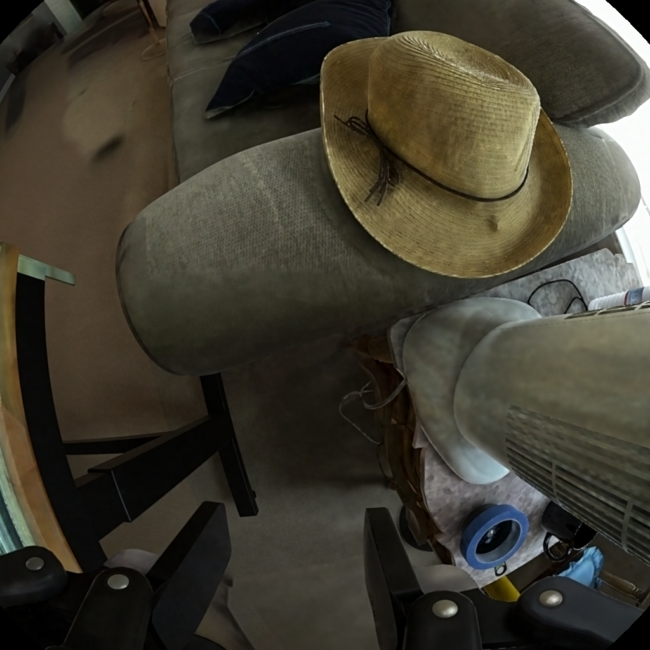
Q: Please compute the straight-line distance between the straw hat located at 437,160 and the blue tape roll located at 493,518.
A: Estimated: 16.8 inches.
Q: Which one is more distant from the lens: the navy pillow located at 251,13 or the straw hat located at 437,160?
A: It's the navy pillow.
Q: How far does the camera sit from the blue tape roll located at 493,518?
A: Its depth is about 11.6 inches.
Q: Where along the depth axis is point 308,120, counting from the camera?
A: About 19.7 inches from the camera.
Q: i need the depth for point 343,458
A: 35.2 inches or so.
